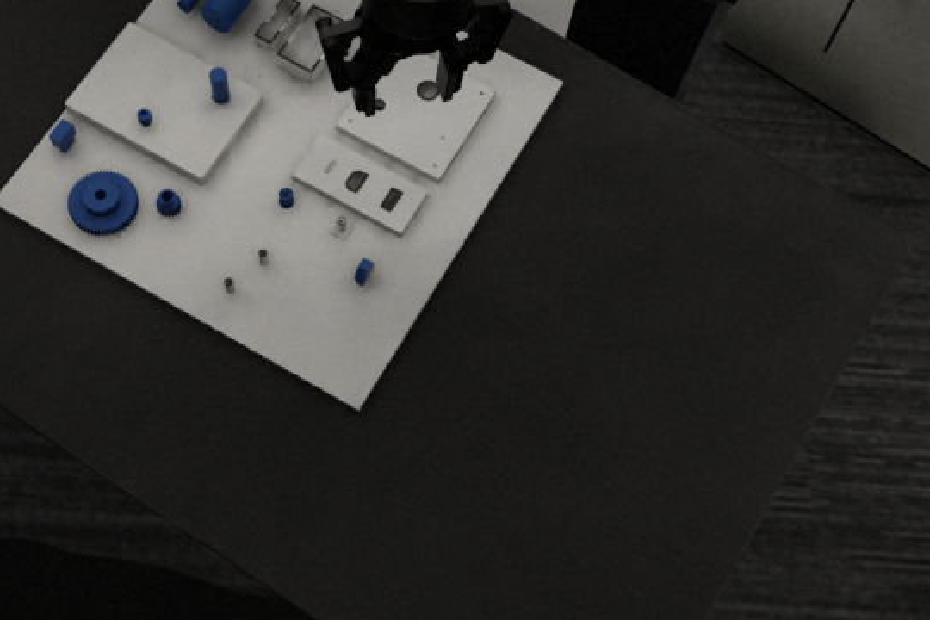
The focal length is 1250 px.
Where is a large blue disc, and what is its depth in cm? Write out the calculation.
Pixel: (102, 209)
Edges: (67, 203), (139, 203)
Apparent span = 139 - 67 = 72 px
True span ≈ 6.4 cm
Distance from the camera = focal length * true span / apparent span = 1250 * 6.4 / 72 = 111.1 cm
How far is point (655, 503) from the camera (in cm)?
105.2
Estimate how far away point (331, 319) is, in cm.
109.5
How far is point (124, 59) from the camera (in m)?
1.167
